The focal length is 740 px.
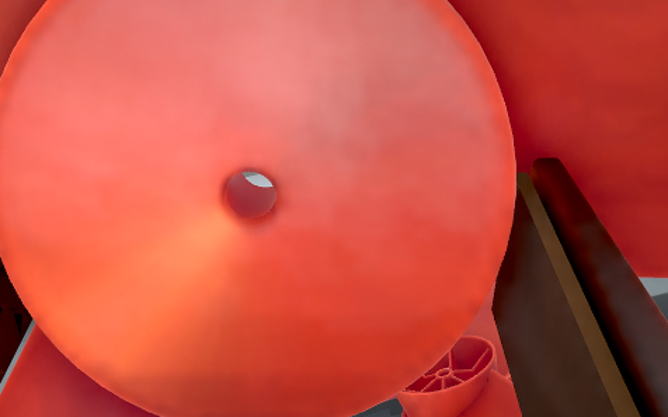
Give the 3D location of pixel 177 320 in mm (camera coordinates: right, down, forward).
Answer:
(-20, 14, 92)

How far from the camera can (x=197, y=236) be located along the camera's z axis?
0.294 ft

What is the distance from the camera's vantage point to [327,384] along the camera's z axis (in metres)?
0.095

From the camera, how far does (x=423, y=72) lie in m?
0.086

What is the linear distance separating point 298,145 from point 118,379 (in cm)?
3.8

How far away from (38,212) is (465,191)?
0.169 ft

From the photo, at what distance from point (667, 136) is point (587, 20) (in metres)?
0.022

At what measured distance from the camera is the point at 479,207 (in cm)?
9.0

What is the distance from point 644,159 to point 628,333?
0.041 meters

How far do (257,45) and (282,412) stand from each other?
0.046 meters

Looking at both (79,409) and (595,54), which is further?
(79,409)

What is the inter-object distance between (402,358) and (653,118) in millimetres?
46

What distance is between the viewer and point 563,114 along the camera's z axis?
0.328ft

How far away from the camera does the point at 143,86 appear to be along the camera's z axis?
85 millimetres

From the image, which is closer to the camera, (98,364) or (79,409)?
(98,364)

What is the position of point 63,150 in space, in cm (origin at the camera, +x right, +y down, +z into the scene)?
(-3.2, -0.7, 8.7)

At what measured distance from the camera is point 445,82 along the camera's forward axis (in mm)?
86

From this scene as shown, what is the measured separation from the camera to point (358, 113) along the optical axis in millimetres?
87

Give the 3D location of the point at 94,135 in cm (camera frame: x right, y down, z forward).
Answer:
(-2.8, -0.9, 8.7)

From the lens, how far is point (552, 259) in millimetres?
84

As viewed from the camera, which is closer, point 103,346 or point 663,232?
point 103,346
